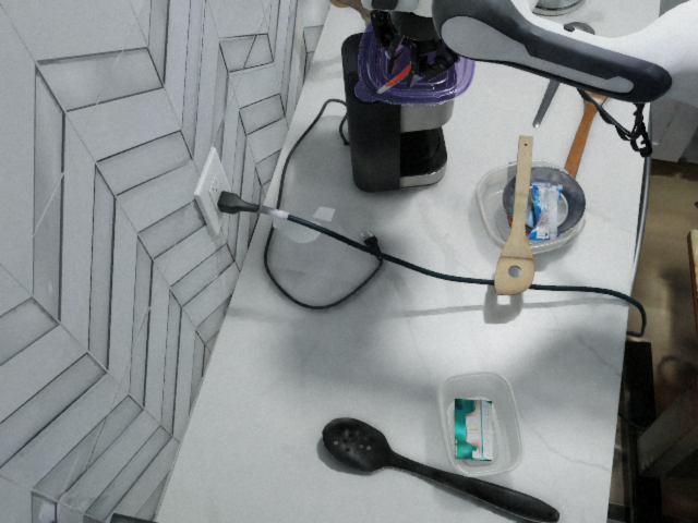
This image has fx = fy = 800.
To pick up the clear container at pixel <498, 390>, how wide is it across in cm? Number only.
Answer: 11.4
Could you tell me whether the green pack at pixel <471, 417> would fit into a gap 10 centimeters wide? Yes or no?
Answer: yes
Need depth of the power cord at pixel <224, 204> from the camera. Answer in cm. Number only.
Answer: 113.6
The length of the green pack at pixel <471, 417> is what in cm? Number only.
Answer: 9.1
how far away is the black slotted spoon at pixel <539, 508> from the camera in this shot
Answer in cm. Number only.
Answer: 113.3
